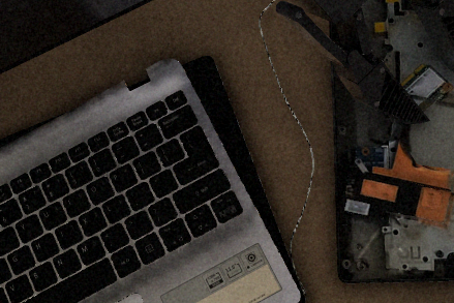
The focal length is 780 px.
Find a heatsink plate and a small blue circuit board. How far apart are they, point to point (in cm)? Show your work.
Heatsink plate: at (404, 176), depth ≈ 52.9 cm
Small blue circuit board: at (368, 160), depth ≈ 53.8 cm
Gap in the image plane ≈ 2.6 cm
Depth gap = 53.8 - 52.9 = 0.9 cm
Total distance = √(gap in the image plane² + depth gap²) = √(2.6² + 0.9²) = 2.8 cm
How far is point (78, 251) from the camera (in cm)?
54.3
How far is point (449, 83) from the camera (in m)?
0.542
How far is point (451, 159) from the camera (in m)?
0.530
